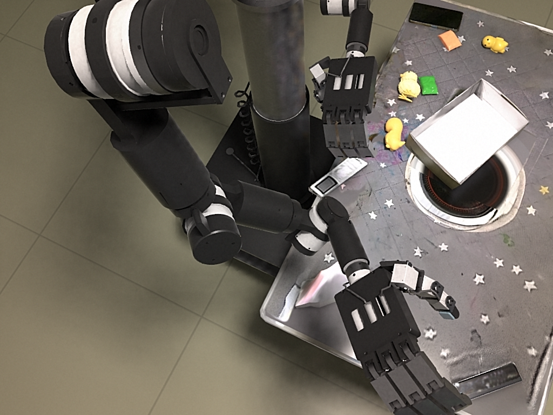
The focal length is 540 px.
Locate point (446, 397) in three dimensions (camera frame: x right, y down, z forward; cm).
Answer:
(24.9, 28.0, 79.2)

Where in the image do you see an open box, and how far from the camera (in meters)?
[436,144], 1.521 meters

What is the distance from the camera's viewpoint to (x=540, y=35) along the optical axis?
1.639 m

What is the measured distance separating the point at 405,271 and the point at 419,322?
571 millimetres

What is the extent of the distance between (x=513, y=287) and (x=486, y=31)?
802 millimetres

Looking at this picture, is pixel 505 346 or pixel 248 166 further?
pixel 248 166

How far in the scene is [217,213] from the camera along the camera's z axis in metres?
0.784

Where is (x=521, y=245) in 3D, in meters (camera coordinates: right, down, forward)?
(0.636, 0.099, 1.399)

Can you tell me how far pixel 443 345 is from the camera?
1.319 meters

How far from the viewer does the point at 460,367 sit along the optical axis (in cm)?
129.7

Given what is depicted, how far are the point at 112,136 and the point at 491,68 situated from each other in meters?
1.297

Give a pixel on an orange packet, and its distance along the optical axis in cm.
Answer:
(449, 36), 163.4 cm

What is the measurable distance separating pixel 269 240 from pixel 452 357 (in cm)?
71.9

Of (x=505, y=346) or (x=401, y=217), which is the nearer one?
(x=505, y=346)

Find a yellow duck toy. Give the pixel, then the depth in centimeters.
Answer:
(395, 125), 150.3 centimeters

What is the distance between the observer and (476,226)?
142.7 centimetres

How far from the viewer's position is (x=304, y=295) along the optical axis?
135.1 cm

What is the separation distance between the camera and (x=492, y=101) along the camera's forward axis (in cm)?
152.7

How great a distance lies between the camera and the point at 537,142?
59.30 inches

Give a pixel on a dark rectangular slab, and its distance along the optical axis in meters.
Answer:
[472, 387], 1.262 meters

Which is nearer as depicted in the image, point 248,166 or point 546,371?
point 546,371

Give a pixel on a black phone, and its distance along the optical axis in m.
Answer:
(435, 19), 1.673 m

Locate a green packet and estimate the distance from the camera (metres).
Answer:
(430,88), 1.567 metres
